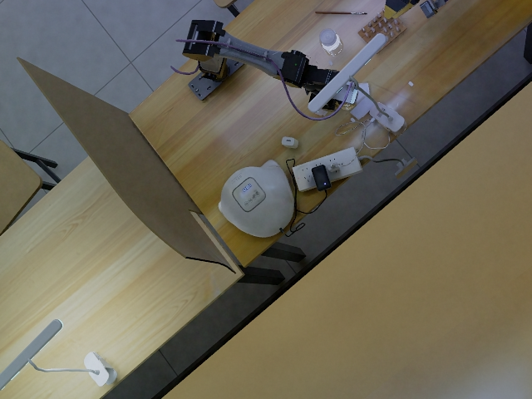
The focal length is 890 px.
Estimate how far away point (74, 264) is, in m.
2.724
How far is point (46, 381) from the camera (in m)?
2.704
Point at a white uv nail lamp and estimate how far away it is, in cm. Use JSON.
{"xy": [250, 195], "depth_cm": 250.7}
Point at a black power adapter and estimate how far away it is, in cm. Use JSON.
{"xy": [320, 174], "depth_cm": 250.6}
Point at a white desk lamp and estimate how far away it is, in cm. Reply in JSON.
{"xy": [383, 112], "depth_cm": 243.8}
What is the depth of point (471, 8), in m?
2.518
